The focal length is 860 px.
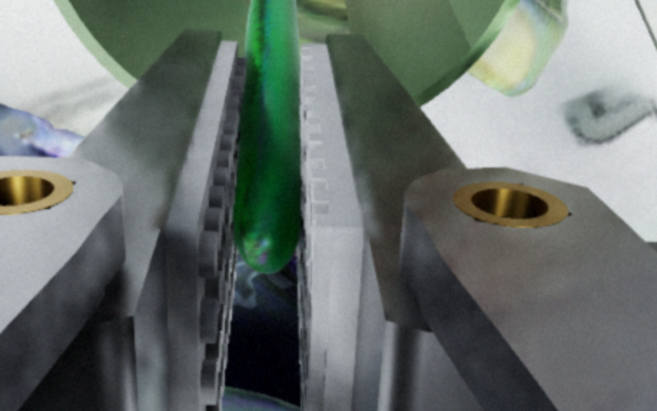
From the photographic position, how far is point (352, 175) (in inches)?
2.49

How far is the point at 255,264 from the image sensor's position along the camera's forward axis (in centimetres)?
8.3

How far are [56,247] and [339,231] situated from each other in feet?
0.07

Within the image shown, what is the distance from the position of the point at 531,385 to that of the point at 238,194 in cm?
5.5

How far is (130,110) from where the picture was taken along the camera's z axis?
0.07m

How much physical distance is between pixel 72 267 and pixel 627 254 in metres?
0.03

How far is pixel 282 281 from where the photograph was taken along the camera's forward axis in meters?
0.37

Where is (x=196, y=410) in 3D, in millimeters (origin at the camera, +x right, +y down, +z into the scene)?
(-9, 14, 59)

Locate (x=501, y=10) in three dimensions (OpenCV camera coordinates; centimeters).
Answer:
(3.2, -3.6, 16.0)

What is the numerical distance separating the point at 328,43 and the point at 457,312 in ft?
0.22

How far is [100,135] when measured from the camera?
66 millimetres

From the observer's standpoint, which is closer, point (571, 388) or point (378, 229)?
point (571, 388)

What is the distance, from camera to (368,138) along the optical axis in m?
0.07

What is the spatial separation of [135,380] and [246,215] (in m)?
0.04

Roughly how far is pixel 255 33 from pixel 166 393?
0.06m

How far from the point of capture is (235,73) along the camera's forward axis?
0.316 ft

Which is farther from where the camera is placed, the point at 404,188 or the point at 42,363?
the point at 404,188

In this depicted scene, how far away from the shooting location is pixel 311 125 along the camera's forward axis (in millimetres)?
74

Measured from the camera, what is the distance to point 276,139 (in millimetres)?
89

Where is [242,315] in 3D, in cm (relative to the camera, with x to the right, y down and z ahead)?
(-3.6, 4.7, 36.1)
